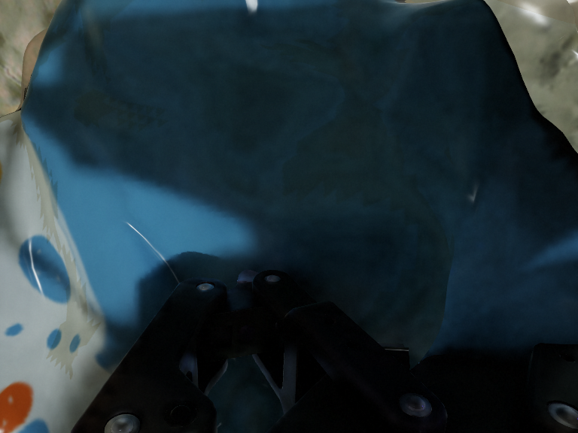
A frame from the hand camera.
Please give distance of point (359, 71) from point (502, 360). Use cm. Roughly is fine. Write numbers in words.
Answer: Seven centimetres
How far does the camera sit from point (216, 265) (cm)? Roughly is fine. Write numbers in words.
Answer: Fourteen centimetres
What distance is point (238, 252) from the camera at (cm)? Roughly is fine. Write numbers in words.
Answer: Fourteen centimetres
